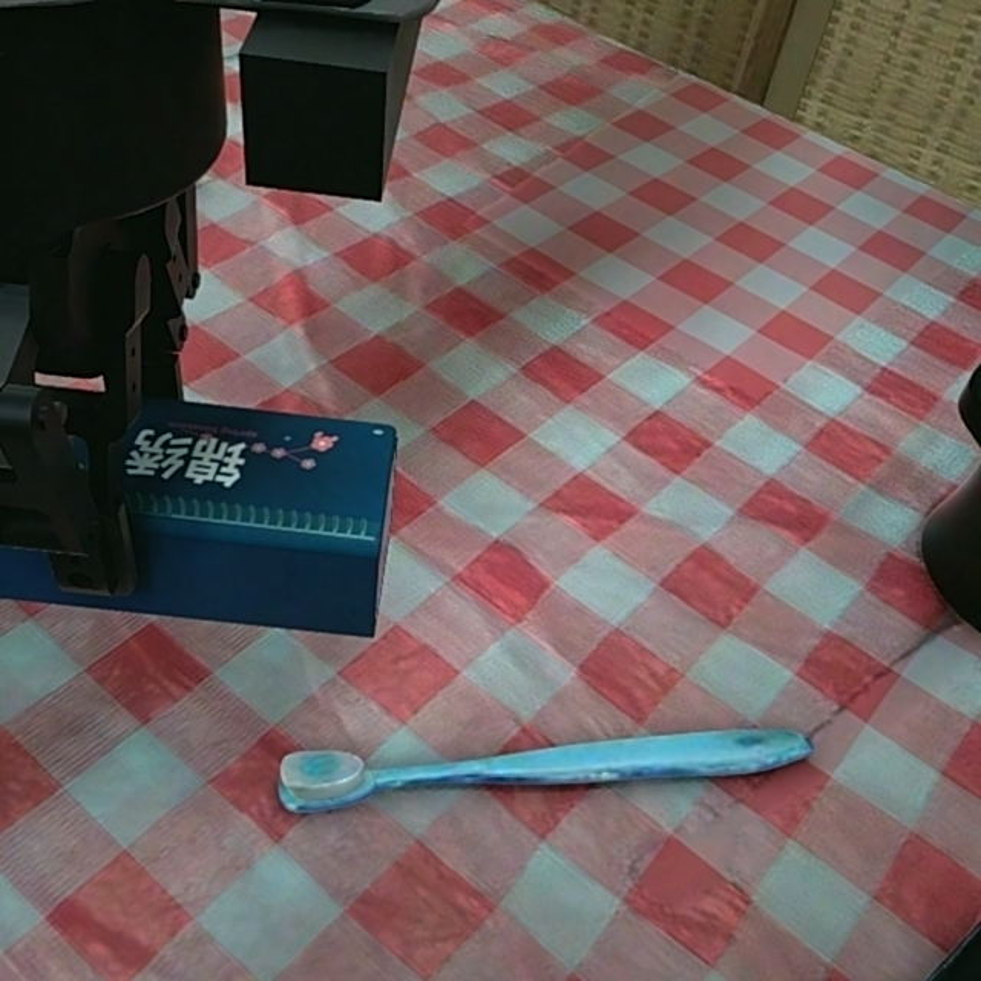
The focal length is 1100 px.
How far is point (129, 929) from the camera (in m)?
0.32
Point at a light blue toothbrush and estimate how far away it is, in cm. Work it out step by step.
Position in the image: (731, 754)
Edges: (279, 783), (806, 757)
Apparent size = sqrt((806 - 279)^2 + (783 - 757)^2) = 528 px
True size ≈ 18.0 cm
Distance = focal length * true size / apparent size = 1100 * 18.0 / 528 = 37.5 cm
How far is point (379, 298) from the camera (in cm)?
54.7
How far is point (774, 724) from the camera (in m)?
0.40
